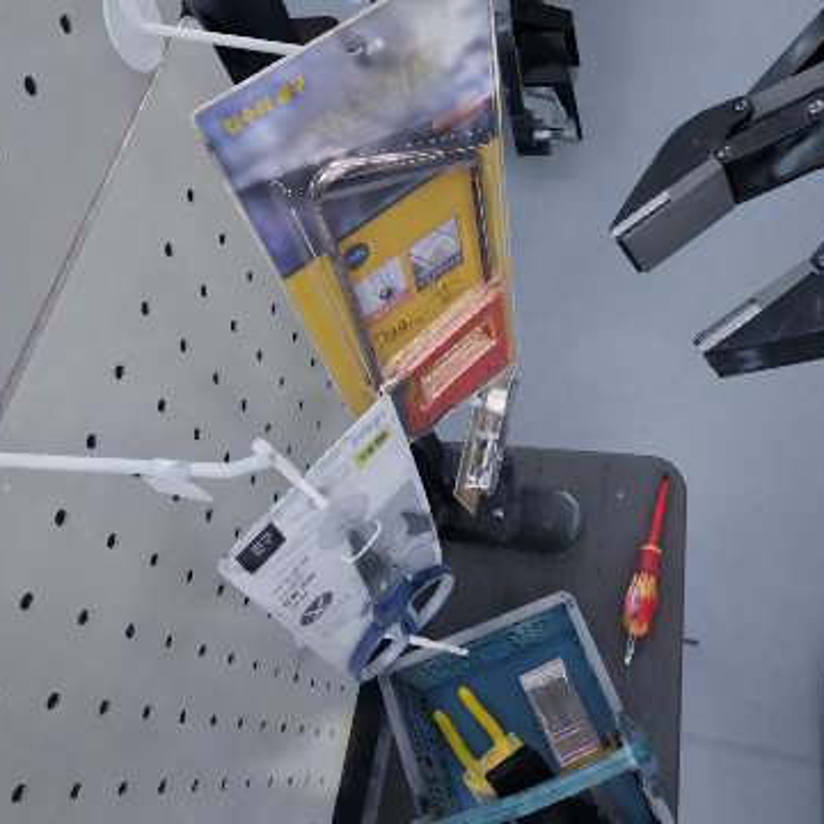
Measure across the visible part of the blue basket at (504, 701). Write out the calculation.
True span: about 19.8 cm
Edge pixels: (405, 769), (622, 705)
Apparent span = sqrt((622 - 405)^2 + (769 - 705)^2) = 226 px
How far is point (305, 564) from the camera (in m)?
0.244
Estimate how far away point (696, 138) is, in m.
0.225
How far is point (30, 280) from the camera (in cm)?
23.1
